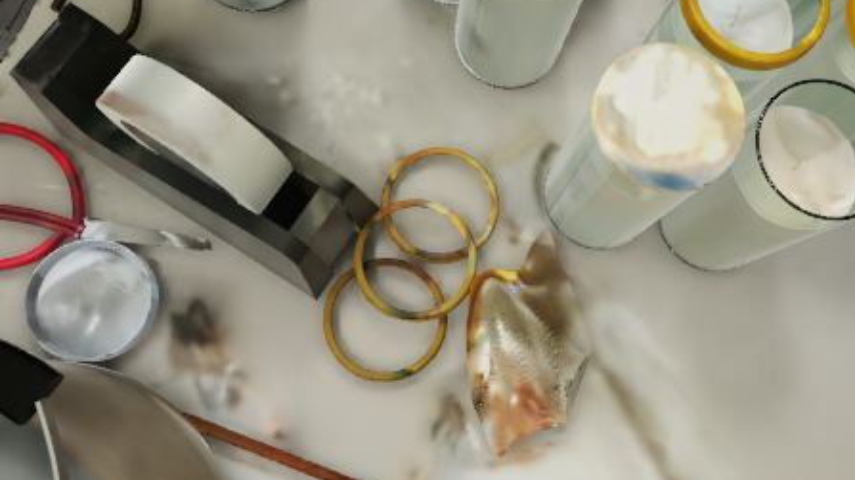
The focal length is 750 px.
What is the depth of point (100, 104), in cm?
34.4
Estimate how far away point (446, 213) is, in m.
0.452
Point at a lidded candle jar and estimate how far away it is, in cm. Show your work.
Location: (639, 127)
Endpoints: (596, 87), (678, 203)
Size in pixels = √((678 − 596)² + (203 − 87)²) = 142 px
Actual size ≈ 7.0 cm
Distance from the camera = focal length × actual size ÷ size in pixels = 750 × 7.0 ÷ 142 = 37.0 cm
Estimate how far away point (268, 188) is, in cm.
36.9
